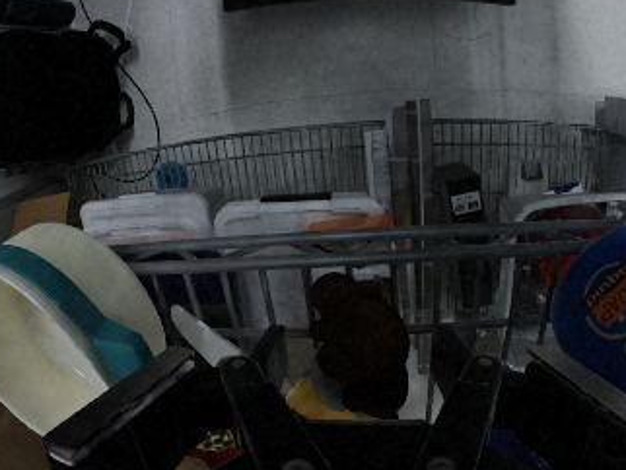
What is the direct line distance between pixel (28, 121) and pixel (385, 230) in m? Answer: 0.804 m
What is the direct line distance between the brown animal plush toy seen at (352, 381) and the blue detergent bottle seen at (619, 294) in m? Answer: 0.106 m
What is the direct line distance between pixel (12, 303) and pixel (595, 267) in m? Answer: 0.320 m
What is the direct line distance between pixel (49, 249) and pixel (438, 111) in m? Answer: 0.826 m
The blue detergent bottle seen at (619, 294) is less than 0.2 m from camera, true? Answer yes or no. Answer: Yes
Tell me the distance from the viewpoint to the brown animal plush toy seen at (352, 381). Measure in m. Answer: 0.126 m
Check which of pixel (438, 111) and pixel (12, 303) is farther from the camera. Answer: Pixel (438, 111)
